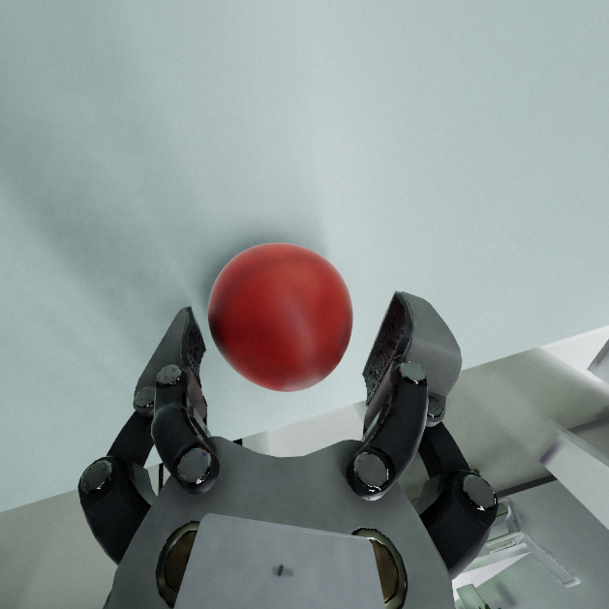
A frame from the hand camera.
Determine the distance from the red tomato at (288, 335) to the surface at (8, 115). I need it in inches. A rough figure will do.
Straight line: 5 inches.
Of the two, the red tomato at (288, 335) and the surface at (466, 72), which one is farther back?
The surface at (466, 72), by depth.
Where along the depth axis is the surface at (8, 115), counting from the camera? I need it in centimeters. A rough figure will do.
9 centimeters from the camera.
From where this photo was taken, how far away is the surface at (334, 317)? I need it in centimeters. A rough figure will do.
Somewhere near 10 centimeters.
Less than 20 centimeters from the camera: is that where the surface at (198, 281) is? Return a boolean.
True
